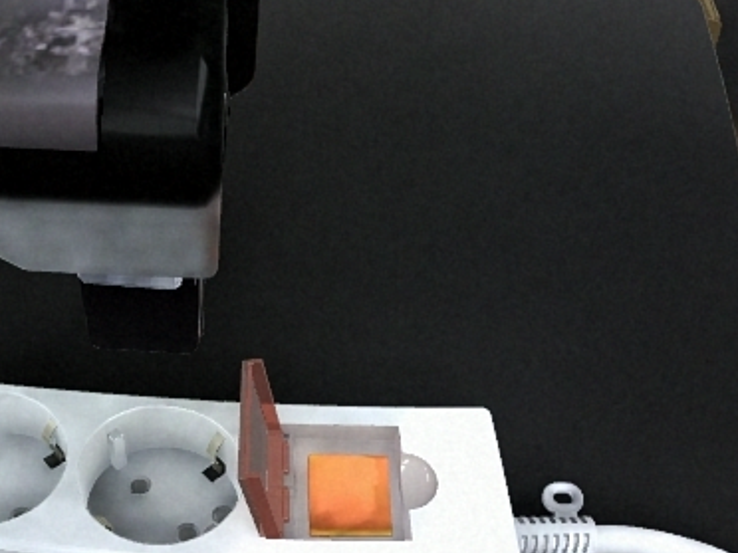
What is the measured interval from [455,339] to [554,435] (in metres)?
0.051

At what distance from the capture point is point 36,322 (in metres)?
0.251

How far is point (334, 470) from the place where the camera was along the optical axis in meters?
0.184

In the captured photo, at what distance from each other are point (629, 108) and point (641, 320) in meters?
0.184

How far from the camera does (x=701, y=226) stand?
35.4 centimetres

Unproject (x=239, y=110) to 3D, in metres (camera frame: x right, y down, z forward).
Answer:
(-0.064, -0.082, 0.373)

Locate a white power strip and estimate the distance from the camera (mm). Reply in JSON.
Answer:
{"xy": [32, 478], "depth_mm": 182}

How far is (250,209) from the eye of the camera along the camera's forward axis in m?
0.316

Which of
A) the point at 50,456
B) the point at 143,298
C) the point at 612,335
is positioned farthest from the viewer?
the point at 612,335

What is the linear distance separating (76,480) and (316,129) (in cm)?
23.9

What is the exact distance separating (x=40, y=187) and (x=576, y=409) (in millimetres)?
237

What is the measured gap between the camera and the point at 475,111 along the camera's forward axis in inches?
15.88

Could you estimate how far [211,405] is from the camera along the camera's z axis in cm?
18.9

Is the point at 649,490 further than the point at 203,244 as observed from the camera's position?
Yes

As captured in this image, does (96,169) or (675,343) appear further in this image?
(675,343)

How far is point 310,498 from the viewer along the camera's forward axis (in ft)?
0.587

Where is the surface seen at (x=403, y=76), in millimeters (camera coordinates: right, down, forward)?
(21, -111, 423)

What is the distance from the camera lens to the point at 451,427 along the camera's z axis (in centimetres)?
19.6
